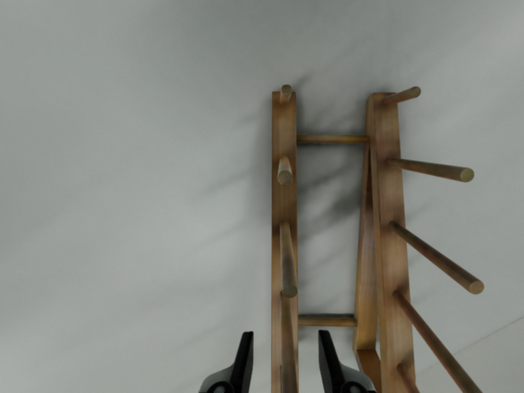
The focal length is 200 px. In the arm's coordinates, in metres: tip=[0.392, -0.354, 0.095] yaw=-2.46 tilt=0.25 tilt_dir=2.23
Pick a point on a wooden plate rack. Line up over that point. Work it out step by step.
Wooden plate rack: pixel (391, 295)
Where the gripper would land: (285, 290)
Error right in the picture ≈ 0.091 m
Error up in the picture ≈ -0.005 m
Picture right, in the arm's axes = (cos(yaw), sin(yaw)) = (cos(-2.46), sin(-2.46)) = (-0.777, -0.630)
Picture up, in the arm's axes = (-sin(yaw), cos(yaw)) = (0.630, -0.777)
Move = error right × picture right + error up × picture up = 0.091 × (-0.777, -0.630) + (-0.005) × (0.630, -0.777) = (-0.074, -0.053) m
New position = tip + move = (0.392, -0.354) + (-0.074, -0.053) = (0.318, -0.407) m
Length of the move = √((-0.074)² + (-0.053)²) = 0.091 m
Lined up before the move (within 0.02 m)? 0.091 ≥ 0.02, so no
